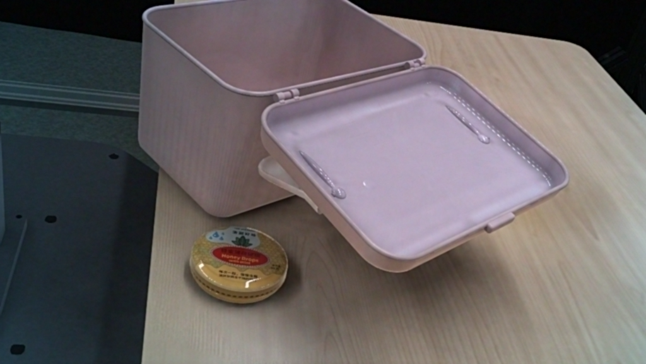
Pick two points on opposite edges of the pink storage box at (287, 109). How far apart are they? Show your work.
Real span ≈ 34.8 cm
Edges: (141, 63), (555, 195)
Span in the image = sqrt((555 - 141)^2 + (195 - 63)^2) = 435 px
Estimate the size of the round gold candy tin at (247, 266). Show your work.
Real span ≈ 7.1 cm
Edges: (190, 256), (286, 273)
Span in the image = sqrt((286 - 190)^2 + (273 - 256)^2) = 97 px
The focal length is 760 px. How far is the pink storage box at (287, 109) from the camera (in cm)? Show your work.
Depth = focal length * real span / span in the image = 760 * 34.8 / 435 = 60.8 cm
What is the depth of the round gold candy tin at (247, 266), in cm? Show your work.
Depth = focal length * real span / span in the image = 760 * 7.1 / 97 = 55.6 cm
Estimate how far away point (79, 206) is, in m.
0.85
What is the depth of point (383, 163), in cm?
56.4
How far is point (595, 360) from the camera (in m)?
0.57
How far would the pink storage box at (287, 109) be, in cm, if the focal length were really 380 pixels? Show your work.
Depth = focal length * real span / span in the image = 380 * 34.8 / 435 = 30.4 cm
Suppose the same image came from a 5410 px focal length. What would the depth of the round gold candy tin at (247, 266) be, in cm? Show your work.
Depth = focal length * real span / span in the image = 5410 * 7.1 / 97 = 396.0 cm
